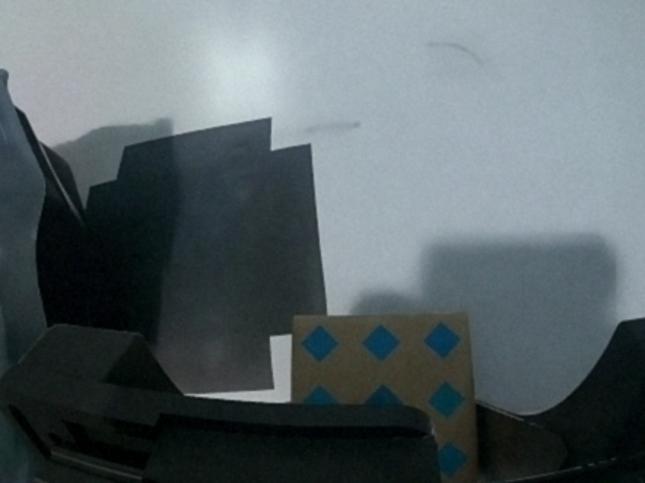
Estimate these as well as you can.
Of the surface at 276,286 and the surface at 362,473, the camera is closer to the surface at 362,473.
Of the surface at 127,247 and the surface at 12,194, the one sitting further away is the surface at 127,247.
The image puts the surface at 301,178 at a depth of 0.222 meters.
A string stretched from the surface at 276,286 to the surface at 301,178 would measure 0.061 meters.
